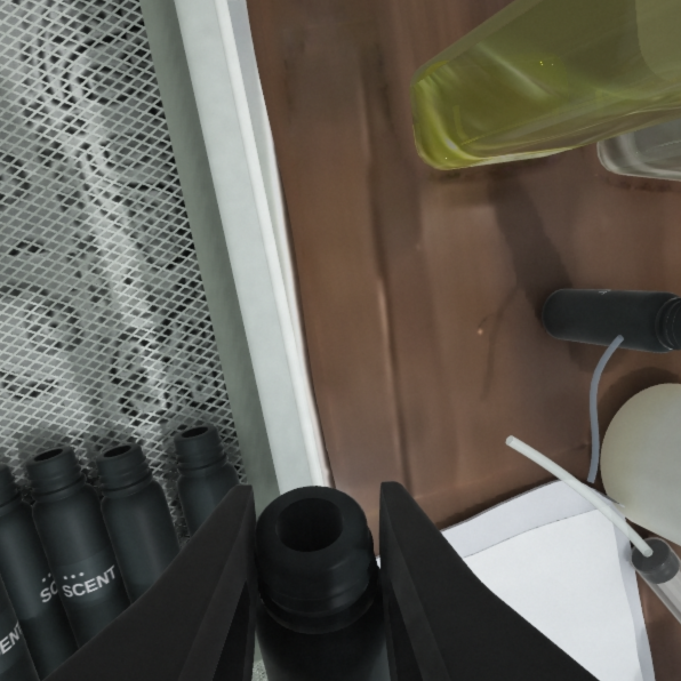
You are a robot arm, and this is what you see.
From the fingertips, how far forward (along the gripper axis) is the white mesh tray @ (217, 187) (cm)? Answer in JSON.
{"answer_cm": 15.3}
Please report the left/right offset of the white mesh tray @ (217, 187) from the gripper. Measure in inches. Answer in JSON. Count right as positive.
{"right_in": -1.4}
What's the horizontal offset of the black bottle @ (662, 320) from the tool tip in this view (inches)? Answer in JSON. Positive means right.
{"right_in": 5.0}
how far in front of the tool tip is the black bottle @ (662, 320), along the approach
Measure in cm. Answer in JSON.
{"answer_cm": 13.4}
